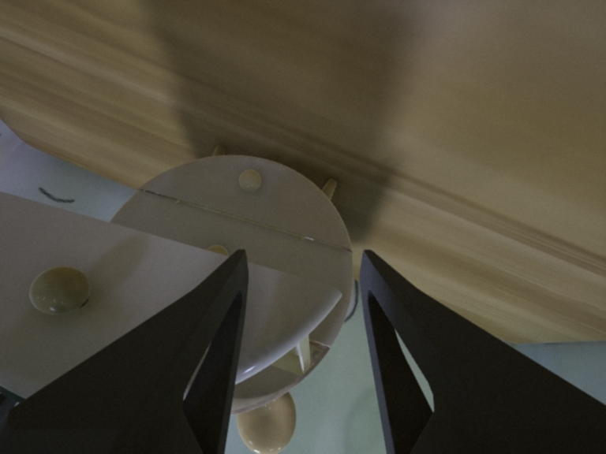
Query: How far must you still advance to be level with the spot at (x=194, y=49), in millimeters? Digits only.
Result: 199
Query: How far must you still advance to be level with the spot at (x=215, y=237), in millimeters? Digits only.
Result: 127
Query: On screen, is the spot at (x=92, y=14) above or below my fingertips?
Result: above
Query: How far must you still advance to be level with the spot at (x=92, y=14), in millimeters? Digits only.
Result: 223
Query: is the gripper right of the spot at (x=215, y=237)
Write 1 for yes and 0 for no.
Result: 1
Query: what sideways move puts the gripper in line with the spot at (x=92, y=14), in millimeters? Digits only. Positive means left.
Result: 172
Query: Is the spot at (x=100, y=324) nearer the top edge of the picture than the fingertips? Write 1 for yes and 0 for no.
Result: 0
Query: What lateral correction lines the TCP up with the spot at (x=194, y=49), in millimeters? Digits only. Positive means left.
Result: 86
